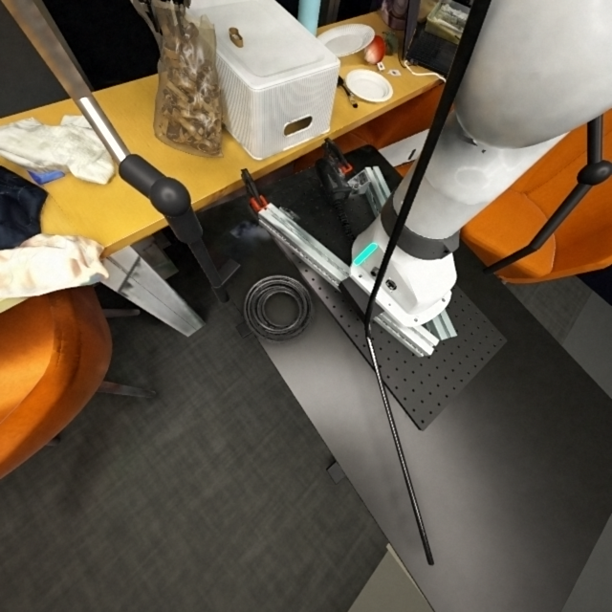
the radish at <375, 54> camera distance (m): 0.844
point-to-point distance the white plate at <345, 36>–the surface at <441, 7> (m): 0.655
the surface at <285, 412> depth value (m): 1.128
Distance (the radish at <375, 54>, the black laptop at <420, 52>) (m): 0.266
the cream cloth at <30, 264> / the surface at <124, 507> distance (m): 1.032
